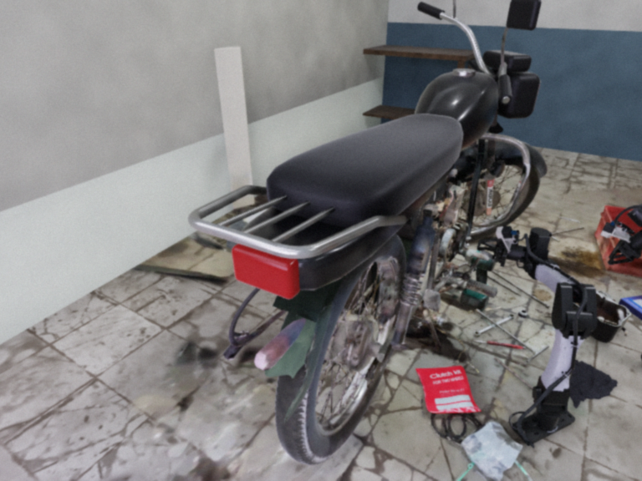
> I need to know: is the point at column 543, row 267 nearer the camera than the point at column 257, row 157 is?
Yes.
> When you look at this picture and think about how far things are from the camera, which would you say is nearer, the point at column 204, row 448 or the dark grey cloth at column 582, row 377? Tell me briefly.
The point at column 204, row 448 is closer.
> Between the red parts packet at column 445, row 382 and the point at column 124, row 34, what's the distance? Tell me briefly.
About 182 centimetres.
